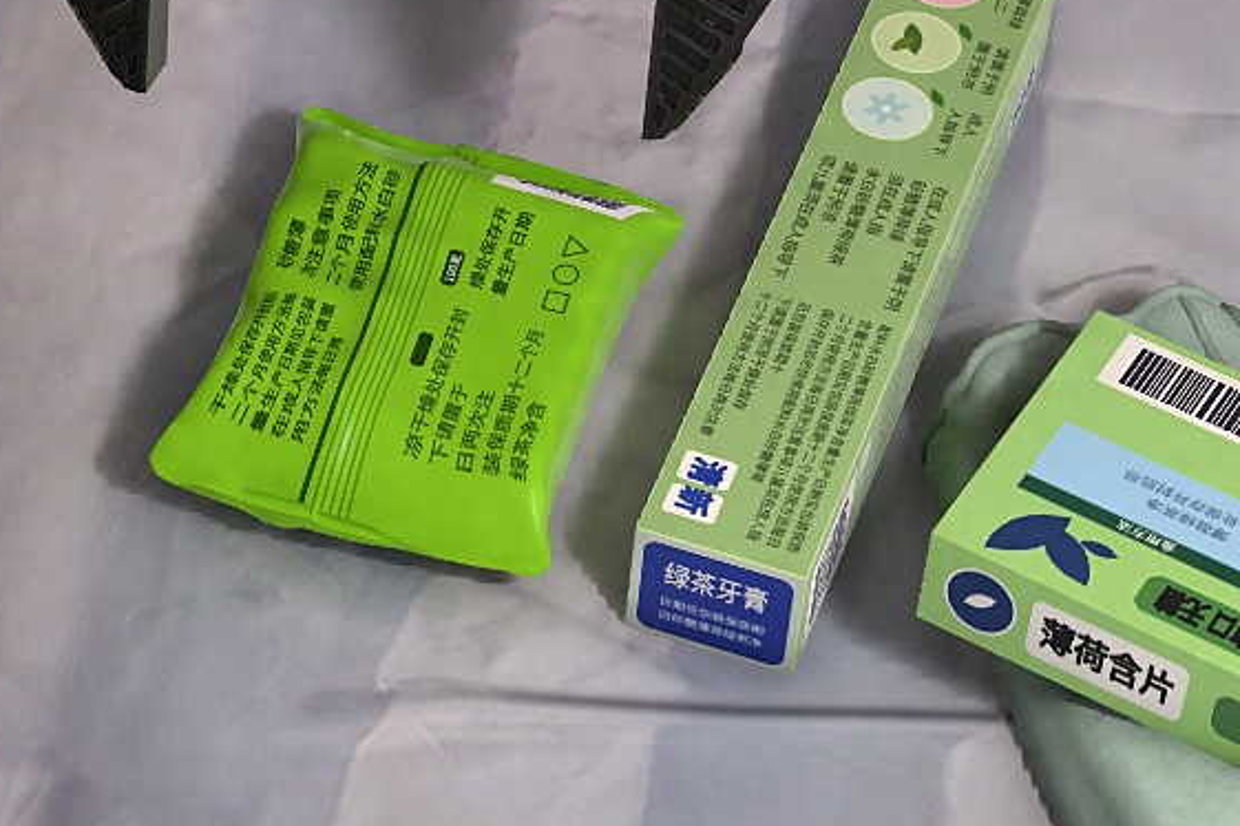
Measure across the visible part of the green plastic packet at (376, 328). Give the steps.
Physical span ≈ 7.6 cm
Edge pixels: (250, 278), (587, 412)
Span in the image = √((587 − 250)² + (412 − 278)²) = 363 px
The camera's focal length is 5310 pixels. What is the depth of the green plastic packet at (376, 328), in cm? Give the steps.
Depth = focal length × physical span ÷ span in the image = 5310 × 7.6 ÷ 363 = 111.2 cm
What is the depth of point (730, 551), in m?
1.06
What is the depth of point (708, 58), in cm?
105.3
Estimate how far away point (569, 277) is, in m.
1.12
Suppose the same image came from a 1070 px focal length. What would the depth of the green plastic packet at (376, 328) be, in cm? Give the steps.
Depth = focal length × physical span ÷ span in the image = 1070 × 7.6 ÷ 363 = 22.4 cm
